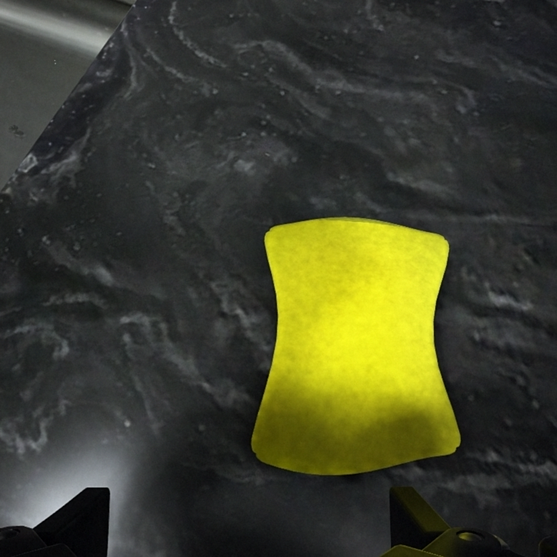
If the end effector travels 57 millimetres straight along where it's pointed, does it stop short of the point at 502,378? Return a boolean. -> false
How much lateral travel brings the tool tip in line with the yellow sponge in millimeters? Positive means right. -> 43
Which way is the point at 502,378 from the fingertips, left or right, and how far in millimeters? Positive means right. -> 106
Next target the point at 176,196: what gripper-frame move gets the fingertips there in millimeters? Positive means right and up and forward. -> -42, 126, 62
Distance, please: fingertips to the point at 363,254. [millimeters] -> 102
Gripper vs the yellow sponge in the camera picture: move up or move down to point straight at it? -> up
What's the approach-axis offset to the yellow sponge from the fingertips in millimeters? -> 15
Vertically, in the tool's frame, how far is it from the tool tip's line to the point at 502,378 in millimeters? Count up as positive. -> 38
